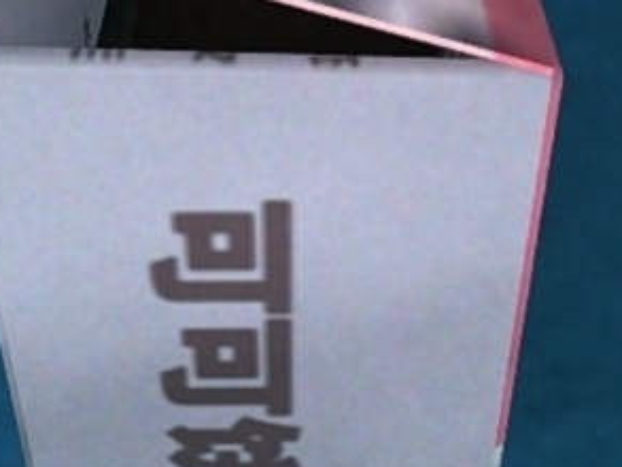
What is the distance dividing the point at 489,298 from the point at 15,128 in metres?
0.039

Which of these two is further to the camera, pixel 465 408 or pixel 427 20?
pixel 465 408

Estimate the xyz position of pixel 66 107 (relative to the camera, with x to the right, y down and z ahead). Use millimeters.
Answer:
(-17, -9, 84)

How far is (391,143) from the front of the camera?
8.6 cm

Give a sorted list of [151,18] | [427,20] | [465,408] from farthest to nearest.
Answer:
[151,18] > [465,408] > [427,20]

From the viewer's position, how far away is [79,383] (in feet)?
0.333

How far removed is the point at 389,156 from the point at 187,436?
3.4 cm

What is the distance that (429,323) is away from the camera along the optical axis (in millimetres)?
98

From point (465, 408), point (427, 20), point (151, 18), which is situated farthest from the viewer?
point (151, 18)

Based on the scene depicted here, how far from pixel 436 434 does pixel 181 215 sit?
0.032 m

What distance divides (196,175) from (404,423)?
3.2cm

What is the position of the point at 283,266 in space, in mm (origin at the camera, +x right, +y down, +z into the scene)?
(-2, 3, 93)

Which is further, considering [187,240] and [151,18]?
[151,18]

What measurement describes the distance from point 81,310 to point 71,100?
0.066ft

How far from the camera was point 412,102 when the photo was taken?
0.084 meters

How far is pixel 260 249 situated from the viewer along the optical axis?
0.303 feet

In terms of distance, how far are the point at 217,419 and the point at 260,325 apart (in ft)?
0.039

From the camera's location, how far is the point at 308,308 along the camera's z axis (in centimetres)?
9.6

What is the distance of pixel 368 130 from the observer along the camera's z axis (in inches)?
3.36

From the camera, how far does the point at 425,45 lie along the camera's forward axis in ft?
0.424

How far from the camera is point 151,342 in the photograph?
0.098m

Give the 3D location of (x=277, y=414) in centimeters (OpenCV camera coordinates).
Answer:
(-0.3, 1.6, 10.4)
